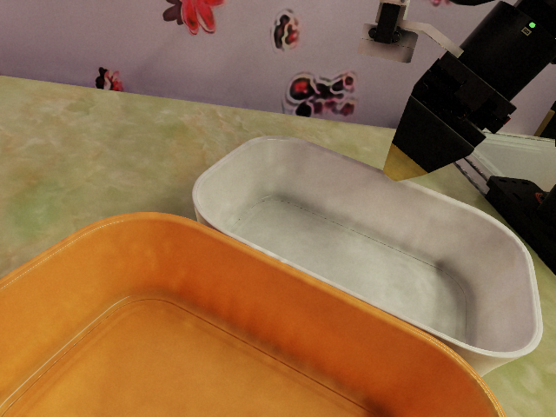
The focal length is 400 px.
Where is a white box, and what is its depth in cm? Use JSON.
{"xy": [410, 248], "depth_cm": 37.6}
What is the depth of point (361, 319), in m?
0.229
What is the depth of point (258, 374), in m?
0.248
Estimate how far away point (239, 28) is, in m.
0.575
